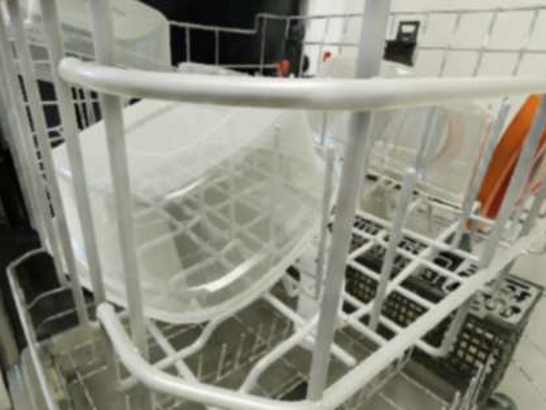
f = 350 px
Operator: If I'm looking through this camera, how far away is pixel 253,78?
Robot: That's 2.2 in.
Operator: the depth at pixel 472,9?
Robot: I'd estimate 17.8 in.
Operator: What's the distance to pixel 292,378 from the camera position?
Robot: Depth: 23.1 in.
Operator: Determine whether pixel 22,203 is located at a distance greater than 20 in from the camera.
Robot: no
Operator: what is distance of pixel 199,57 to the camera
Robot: Maybe 38.9 in.
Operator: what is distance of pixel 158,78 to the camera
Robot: 2.3 in.
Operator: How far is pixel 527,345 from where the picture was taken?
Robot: Its depth is about 23.5 in.
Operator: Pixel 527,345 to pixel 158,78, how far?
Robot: About 28.9 in apart.
